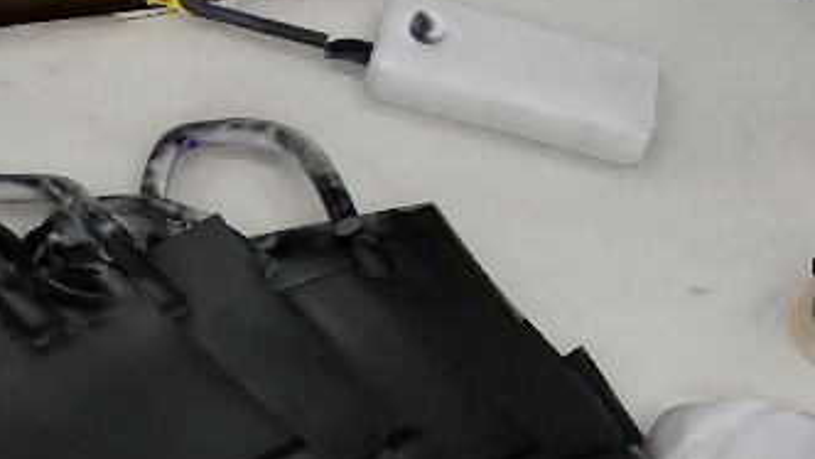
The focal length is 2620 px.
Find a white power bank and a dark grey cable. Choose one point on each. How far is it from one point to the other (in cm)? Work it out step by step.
White power bank: pixel (413, 35), depth ≈ 140.7 cm
Dark grey cable: pixel (185, 3), depth ≈ 143.0 cm
Gap across the image ≈ 12.3 cm
Depth gap = 143.0 − 140.7 = 2.3 cm
Distance = √(gap across the image² + depth gap²) = √(12.3² + 2.3²) = 12.5 cm
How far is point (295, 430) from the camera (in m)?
1.253
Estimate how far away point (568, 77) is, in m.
1.408
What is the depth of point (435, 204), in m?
1.341
